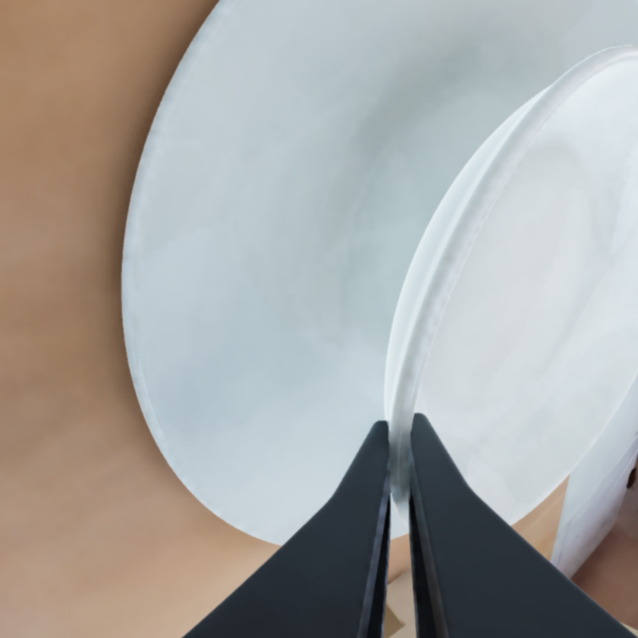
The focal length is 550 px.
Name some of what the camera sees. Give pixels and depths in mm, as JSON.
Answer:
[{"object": "deep dish", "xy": [572, 199], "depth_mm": 154}]

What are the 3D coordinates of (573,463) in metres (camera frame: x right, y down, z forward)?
(0.091, 0.056, 0.181)

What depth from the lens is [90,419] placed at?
0.151 m

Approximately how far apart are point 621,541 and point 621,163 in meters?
0.869

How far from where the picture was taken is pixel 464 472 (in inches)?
6.35

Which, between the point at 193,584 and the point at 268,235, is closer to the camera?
the point at 268,235

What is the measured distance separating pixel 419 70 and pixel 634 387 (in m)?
0.519

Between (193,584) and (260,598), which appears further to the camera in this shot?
(193,584)

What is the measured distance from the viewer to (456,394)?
0.516ft

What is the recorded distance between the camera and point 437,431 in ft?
0.506

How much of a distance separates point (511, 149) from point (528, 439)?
128mm

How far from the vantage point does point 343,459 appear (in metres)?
0.191

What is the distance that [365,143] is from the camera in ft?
0.488

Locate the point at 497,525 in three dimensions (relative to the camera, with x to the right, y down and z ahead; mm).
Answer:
(22, 28, 66)

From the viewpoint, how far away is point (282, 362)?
15.8cm

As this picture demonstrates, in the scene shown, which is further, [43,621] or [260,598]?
[43,621]

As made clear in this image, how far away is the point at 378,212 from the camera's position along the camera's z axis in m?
0.168

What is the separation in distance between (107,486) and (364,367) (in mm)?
96
